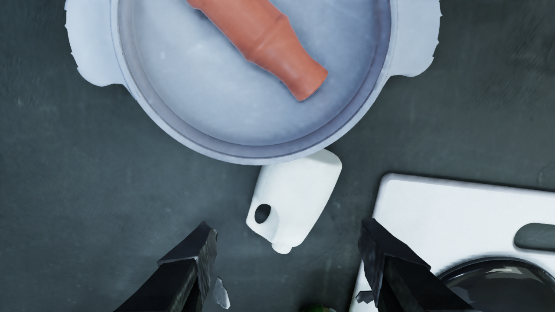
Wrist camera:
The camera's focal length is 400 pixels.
The 3D distance between the spot at (538, 160) and the spot at (436, 151) comes to 67 mm.
Looking through the camera, the small white toy jug at (317, 173) is about 220 mm away.
The toy bottle at (296, 69) has a depth from the camera of 195 mm.
The range from the camera to the spot at (129, 83) is 174 mm.
From the viewpoint of this photo, the spot at (56, 113) is 232 mm away.
The segment joining the toy bottle at (296, 69) and the spot at (108, 26) has a length of 85 mm.
Of the spot at (108, 26) and the spot at (436, 151), the one in front from the camera's view is the spot at (108, 26).
